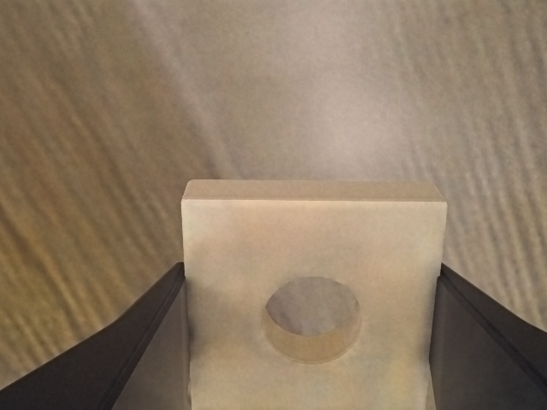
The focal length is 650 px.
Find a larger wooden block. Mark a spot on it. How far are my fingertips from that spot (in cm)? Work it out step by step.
Where the fingertips would meet: pixel (313, 295), depth ≈ 11.7 cm
Larger wooden block: pixel (237, 372), depth ≈ 11.5 cm
Forward = object depth - fingertip depth = 11.5 - 11.7 = -0.2 cm
Right of the fingertips ≈ -1.4 cm
Down from the fingertips ≈ 1.3 cm
Distance = √(forward² + right² + down²) = √((-0.2)² + (-1.4)² + 1.3²) = 1.9 cm
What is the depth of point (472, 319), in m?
0.091
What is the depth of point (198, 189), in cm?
10.7
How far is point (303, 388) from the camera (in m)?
0.116
